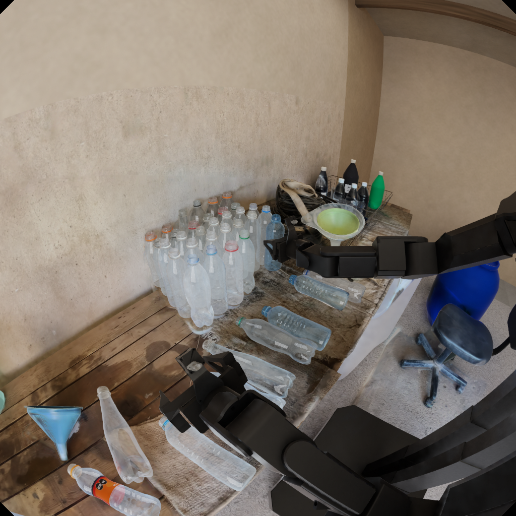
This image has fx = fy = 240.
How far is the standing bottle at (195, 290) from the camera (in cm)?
61.8
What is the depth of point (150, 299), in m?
0.752
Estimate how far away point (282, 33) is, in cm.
78.6
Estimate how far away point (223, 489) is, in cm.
31.3
